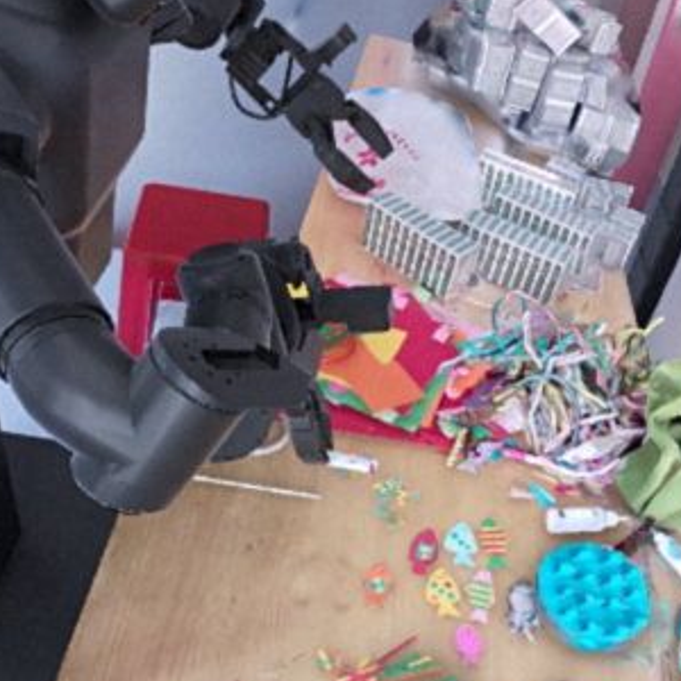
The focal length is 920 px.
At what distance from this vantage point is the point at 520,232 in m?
1.543

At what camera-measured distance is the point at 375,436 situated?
4.066 ft

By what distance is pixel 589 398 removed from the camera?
1.308 metres

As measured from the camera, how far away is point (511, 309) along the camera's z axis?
1.517m

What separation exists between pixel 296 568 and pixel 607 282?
0.853 metres

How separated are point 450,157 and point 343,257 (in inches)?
10.61

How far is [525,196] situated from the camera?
5.377ft

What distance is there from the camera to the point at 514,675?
980 mm

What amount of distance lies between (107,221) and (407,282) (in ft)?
1.789

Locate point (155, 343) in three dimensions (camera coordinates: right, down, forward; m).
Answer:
(-0.117, 0.004, 0.628)

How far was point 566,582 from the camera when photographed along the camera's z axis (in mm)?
1054

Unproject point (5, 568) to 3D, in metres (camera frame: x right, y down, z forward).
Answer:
(-0.525, 0.368, 1.530)

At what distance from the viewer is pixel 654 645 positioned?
102.8 cm

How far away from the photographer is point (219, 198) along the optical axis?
2.148 m

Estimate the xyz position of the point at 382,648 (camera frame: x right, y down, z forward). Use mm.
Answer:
(45, 341, 993)

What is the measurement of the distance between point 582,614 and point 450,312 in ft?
1.979
